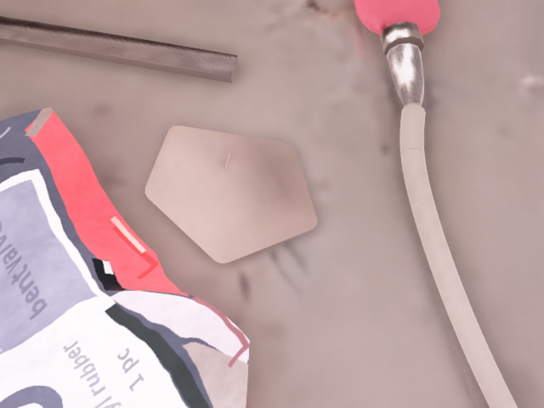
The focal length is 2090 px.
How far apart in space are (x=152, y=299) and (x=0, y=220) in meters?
0.110

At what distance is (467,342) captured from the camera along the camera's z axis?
3.967 ft

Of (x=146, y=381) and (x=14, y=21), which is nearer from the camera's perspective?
(x=146, y=381)

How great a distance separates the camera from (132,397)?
1178mm

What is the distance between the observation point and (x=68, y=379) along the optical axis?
118.6 cm

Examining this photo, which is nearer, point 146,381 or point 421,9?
point 146,381

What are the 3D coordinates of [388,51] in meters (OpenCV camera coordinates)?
(0.073, -0.096, 1.320)

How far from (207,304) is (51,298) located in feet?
0.305

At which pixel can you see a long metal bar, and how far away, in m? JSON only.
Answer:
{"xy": [188, 59], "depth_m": 1.332}

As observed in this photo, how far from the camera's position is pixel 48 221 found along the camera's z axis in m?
1.241

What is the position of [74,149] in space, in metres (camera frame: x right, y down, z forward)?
(-0.120, -0.033, 1.266)

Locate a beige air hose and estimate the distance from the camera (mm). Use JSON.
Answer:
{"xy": [470, 339], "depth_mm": 1209}

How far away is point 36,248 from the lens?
1.228 meters

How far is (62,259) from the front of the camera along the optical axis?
4.014 feet

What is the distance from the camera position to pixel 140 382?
1.180 meters

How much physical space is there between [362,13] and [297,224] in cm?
15.3

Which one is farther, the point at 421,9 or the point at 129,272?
the point at 421,9

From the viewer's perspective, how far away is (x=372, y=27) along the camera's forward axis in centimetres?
132.5

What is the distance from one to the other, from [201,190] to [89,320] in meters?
0.126
